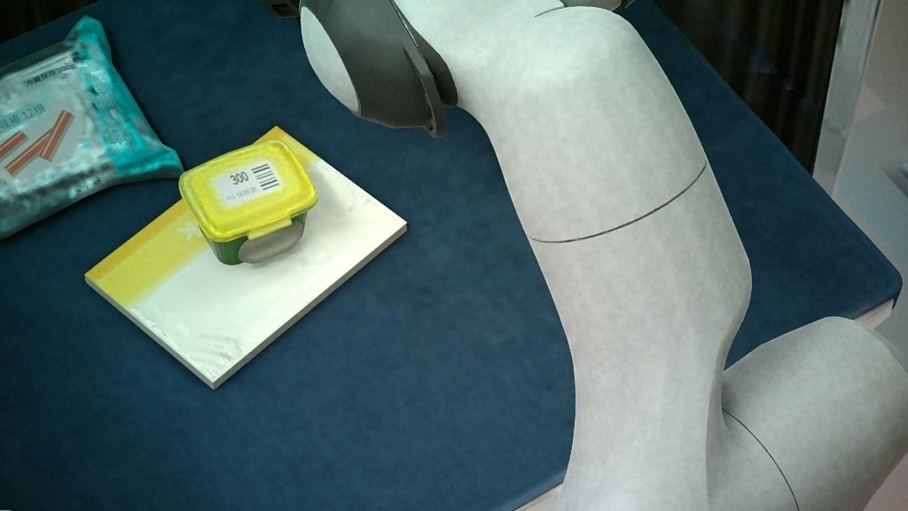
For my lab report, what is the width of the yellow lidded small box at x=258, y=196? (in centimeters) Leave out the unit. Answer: 9
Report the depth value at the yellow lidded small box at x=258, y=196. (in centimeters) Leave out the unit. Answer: 192
